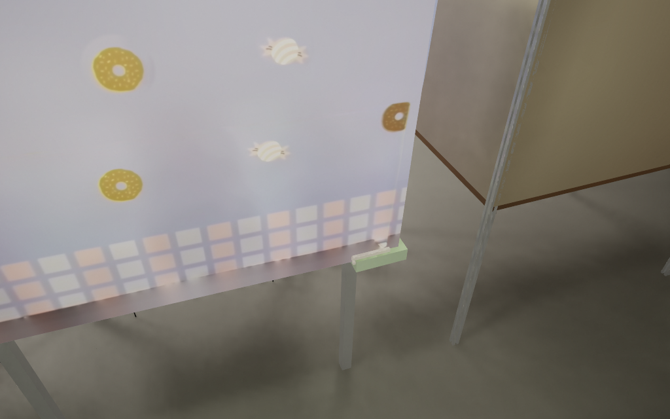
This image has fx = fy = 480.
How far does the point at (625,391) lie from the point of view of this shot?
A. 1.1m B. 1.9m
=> B
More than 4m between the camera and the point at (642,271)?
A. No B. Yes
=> A
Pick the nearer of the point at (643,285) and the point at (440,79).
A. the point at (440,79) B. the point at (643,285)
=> A
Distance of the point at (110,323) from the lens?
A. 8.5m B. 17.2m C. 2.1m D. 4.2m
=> C
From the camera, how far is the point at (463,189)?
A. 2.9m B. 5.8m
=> A
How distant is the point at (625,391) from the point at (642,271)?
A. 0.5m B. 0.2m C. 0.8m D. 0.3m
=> C
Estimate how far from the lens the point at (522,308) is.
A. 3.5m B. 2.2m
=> B
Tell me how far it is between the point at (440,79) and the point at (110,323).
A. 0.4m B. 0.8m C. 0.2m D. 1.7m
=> D
